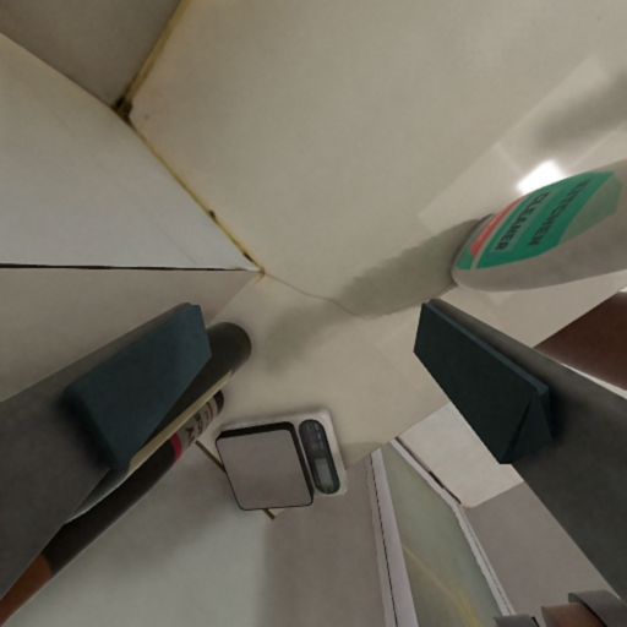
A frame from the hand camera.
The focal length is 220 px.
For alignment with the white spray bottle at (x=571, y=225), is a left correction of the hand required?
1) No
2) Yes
1)
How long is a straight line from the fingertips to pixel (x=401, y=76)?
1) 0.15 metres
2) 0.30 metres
2)
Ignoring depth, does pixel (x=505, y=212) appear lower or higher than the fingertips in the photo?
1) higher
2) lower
1)
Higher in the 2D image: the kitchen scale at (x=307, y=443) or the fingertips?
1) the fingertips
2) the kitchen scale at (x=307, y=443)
1)
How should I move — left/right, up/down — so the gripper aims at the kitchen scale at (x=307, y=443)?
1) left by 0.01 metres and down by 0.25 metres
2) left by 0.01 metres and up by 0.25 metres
1)
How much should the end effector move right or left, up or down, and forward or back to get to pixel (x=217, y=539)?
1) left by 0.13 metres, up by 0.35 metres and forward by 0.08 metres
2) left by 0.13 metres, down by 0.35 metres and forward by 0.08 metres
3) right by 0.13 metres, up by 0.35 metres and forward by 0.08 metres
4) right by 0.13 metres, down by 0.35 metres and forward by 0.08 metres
2)
